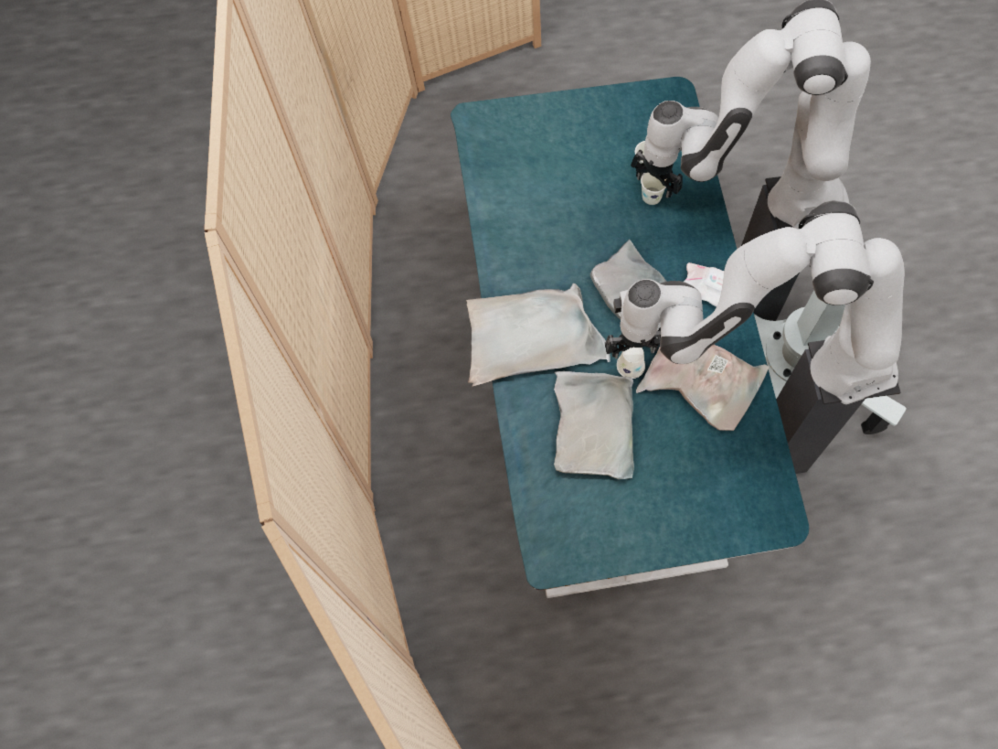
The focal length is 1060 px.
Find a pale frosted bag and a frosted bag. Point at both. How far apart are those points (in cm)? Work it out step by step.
Pale frosted bag: pixel (519, 340), depth ~ 266.9 cm
Frosted bag: pixel (711, 389), depth ~ 264.7 cm
Difference across the image ~ 49.7 cm
Depth difference = 266.9 - 264.7 = 2.2 cm
Total distance = sqrt(difference across the image**2 + depth difference**2) = sqrt(49.7**2 + 2.2**2) = 49.7 cm
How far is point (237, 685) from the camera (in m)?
3.05
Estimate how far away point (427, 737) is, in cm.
200.1
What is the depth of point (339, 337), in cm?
284.8
